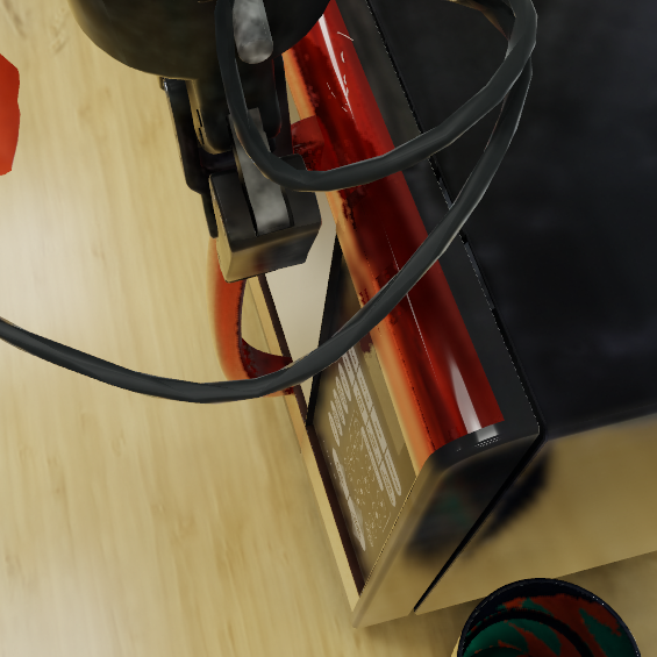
Determine the additional camera distance of the point at (159, 241) over the dark cup at pixel (578, 631).
(A) 0.129 meters
(B) 0.188 meters
(C) 0.089 meters
=> B
Determine the additional camera distance of the point at (72, 318) over the point at (397, 241).
(A) 0.648 meters
(B) 2.959 meters
(C) 0.303 meters
(D) 1.384 meters
=> C
Determine the additional camera distance of the point at (165, 431) over the point at (380, 212).
(A) 0.159 meters
(B) 0.095 meters
(C) 0.267 meters
=> C
How far is the point at (522, 280) from me, looking through this camera?
(A) 0.510 meters
(B) 0.341 meters
=> B
So how far is the dark cup at pixel (578, 631) from the point at (522, 280)?
(A) 0.222 meters
(B) 0.110 meters
(C) 0.055 meters
=> A
Quick check: how far is the point at (397, 241) from the point at (159, 241)?
(A) 0.356 meters
(B) 0.179 meters
(C) 0.711 meters
=> A
I want to know how far the point at (406, 112) is from the point at (72, 318).
(A) 0.346 meters
(B) 0.488 meters
(C) 0.246 meters
=> A
Quick one: depth of the point at (406, 112)?
(A) 0.163 meters
(B) 0.245 meters
(C) 0.367 meters
=> C
